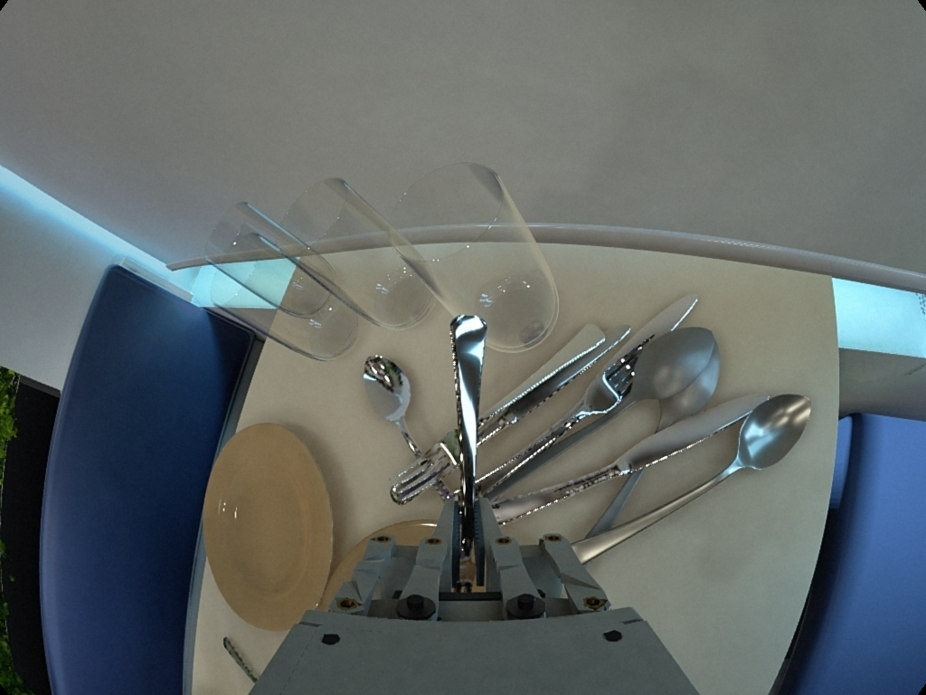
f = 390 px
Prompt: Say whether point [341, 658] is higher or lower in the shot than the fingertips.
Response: lower

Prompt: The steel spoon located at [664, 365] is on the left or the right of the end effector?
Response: right

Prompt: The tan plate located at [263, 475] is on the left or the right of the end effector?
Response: left

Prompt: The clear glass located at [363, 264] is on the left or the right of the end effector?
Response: left

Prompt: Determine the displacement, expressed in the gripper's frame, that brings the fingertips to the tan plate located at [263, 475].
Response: left 220 mm / down 46 mm / forward 192 mm

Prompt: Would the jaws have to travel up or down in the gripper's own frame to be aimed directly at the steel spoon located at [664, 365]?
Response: up

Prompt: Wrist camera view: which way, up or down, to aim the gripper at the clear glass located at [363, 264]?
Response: up

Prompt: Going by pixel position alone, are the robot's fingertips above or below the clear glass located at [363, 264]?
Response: below

